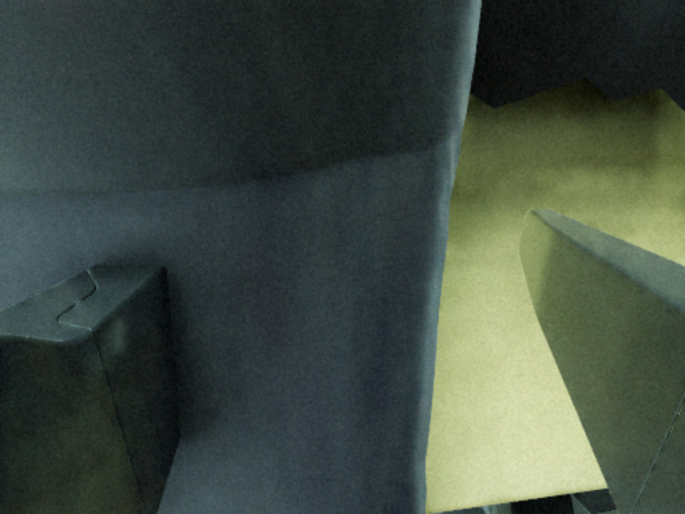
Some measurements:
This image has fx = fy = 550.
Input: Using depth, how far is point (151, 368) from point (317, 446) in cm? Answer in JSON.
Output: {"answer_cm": 3.2}
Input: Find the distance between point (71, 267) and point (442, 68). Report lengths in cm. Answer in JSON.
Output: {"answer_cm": 6.0}
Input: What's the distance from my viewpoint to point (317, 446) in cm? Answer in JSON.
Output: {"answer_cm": 9.2}
